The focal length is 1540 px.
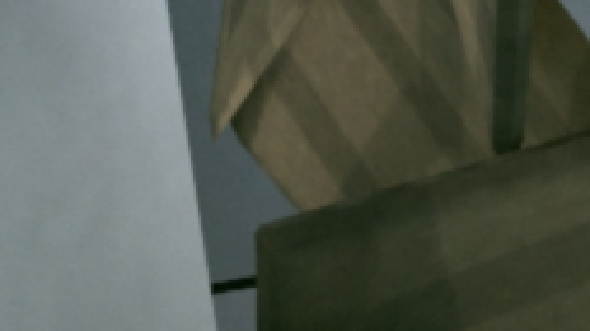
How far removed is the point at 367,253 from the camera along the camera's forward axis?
0.625ft

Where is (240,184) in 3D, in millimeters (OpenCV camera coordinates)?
(-25, 9, 700)

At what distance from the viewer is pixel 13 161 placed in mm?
450

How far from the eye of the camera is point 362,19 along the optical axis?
0.28m

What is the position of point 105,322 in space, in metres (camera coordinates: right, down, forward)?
(-0.057, 0.047, 0.468)

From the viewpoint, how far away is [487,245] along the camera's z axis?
0.642ft

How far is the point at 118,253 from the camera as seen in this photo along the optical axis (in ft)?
1.57

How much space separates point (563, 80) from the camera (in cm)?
19.9

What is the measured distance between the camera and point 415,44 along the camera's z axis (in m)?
0.26

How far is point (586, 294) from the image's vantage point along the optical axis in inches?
8.28

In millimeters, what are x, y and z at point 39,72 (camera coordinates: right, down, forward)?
(-76, -28, 465)

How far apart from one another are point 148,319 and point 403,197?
1.004ft

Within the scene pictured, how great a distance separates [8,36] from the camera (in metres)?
0.46

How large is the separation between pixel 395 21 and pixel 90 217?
0.745 feet

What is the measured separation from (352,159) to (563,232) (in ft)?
0.34
